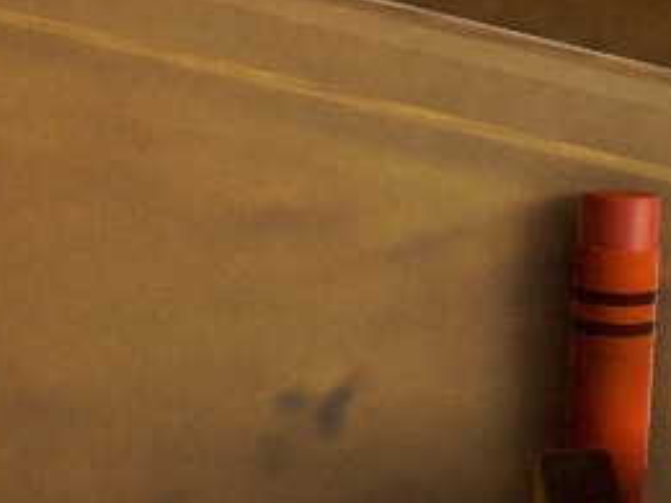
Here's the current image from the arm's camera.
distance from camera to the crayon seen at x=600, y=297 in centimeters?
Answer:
16.5
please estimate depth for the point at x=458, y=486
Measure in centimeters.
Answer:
17.6
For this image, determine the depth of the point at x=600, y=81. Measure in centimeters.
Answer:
17.2
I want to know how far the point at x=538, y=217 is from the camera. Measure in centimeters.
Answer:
17.2
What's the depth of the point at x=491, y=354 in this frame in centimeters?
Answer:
17.4
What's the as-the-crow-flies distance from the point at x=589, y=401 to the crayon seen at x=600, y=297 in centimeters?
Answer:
1.0
